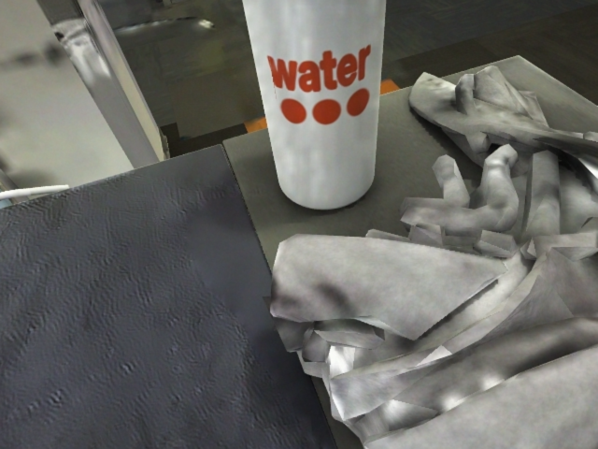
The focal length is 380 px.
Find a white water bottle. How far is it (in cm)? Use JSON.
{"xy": [337, 58], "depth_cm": 23.1}
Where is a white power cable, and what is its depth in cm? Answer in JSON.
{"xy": [2, 196], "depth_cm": 37.5}
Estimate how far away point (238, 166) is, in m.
0.390
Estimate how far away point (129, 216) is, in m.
0.367
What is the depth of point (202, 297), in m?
0.303
